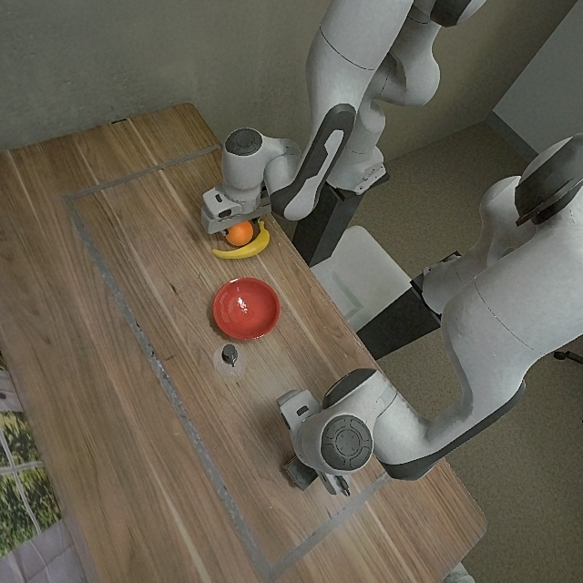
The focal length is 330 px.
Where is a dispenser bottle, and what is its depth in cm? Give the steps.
Pixel: (230, 367)
Endpoints: (213, 363), (245, 363)
Span in pixels = 245 - 213 = 32 px
Actual span ≈ 6.5 cm
Distance from the camera = focal length * actual span / span in pixels = 330 * 6.5 / 32 = 67.0 cm
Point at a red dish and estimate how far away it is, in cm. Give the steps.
Pixel: (243, 312)
Endpoints: (212, 308), (279, 308)
Span in pixels = 279 - 212 = 67 px
Actual span ≈ 16.3 cm
Distance from the camera = focal length * actual span / span in pixels = 330 * 16.3 / 67 = 80.3 cm
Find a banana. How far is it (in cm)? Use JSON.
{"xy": [242, 251], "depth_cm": 88.8}
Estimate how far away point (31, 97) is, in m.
0.863
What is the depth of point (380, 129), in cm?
87.6
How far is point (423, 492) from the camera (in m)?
0.747
